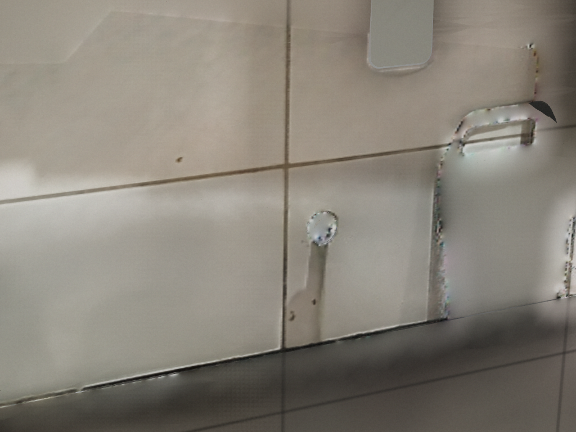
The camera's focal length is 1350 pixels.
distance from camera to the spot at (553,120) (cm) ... 167
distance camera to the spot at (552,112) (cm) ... 166
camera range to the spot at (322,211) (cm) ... 156
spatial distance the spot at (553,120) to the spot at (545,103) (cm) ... 3
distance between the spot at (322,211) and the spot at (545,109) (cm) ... 32
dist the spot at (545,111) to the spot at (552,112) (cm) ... 1
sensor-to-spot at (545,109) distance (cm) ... 166
